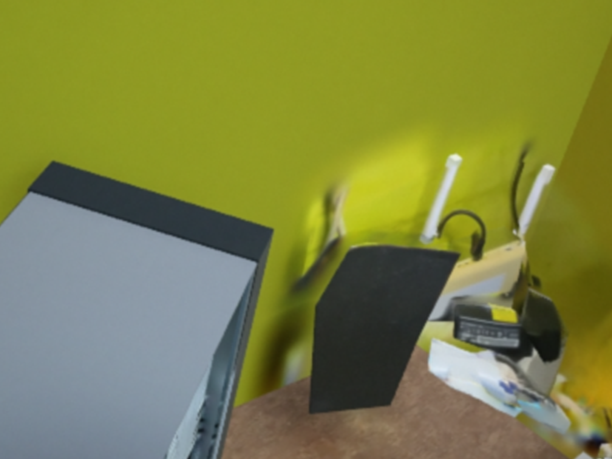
**Could you estimate how far the black block at pixel <509, 333> is from the camera? Measure in centimetres.**
127.7

**Find the real distance, not the image one, between pixel <333, 399> and the dark flat panel at pixel <362, 340>. Measure in centimetres.**
7.0

**What is the Euclidean distance between the crumpled white bag at pixel <487, 387> and pixel <8, 431>? Measure in centimetres.**
70.5

**In this picture, how far from the camera is pixel <8, 431>? Measure in centimetres.**
58.9

**Find the real distance, not the image one, between the black block at pixel <509, 333> and pixel <108, 241>. Measure in centimetres.**
66.2

